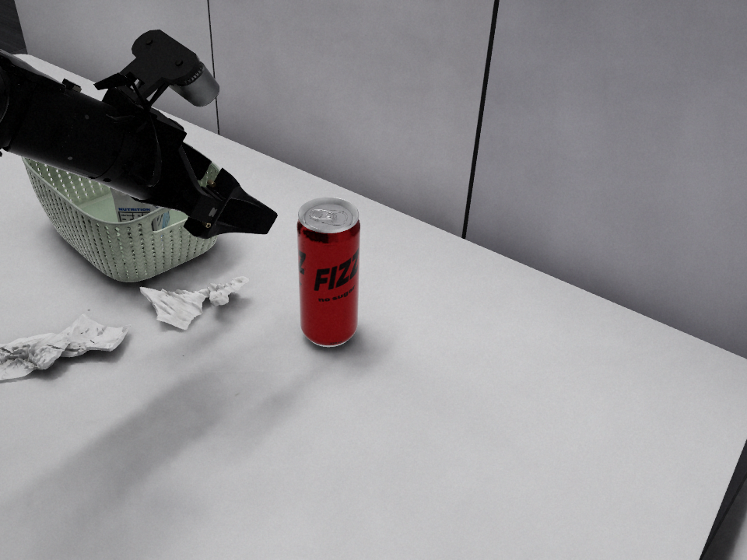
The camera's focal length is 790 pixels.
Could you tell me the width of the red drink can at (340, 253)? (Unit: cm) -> The width across the red drink can at (340, 253) works out to 5.7 centimetres.
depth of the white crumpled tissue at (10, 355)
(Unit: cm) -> The image puts the white crumpled tissue at (10, 355) at a depth of 72.6 centimetres.
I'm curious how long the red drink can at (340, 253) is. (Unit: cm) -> In the real world, the longest dimension of the red drink can at (340, 253) is about 14.8 centimetres.
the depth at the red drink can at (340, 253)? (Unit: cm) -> From the viewpoint of this photo, the red drink can at (340, 253) is 70.5 centimetres away.
